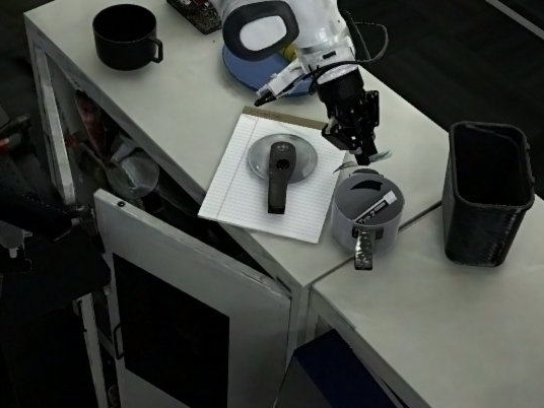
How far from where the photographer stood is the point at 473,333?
162.0cm

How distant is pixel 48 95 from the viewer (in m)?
2.059

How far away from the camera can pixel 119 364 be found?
2.282m

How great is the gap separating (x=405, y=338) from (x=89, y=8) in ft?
3.384

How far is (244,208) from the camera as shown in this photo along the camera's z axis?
5.818 feet

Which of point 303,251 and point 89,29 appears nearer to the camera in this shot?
point 303,251

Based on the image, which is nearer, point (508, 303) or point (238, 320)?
point (508, 303)

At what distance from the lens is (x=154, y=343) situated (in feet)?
6.942

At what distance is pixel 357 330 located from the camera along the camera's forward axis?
1.614 metres

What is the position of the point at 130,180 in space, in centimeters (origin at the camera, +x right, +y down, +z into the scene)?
(-30.5, -5.1, 217.6)

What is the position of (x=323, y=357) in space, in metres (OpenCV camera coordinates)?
(0.082, 0.245, 1.614)

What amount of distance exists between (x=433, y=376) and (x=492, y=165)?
0.415 meters

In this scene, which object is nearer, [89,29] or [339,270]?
[339,270]

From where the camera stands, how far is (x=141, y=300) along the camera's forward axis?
203.1 centimetres

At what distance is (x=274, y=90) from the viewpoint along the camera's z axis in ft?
5.159

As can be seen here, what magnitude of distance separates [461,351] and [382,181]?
324mm

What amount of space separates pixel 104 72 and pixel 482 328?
2.970ft
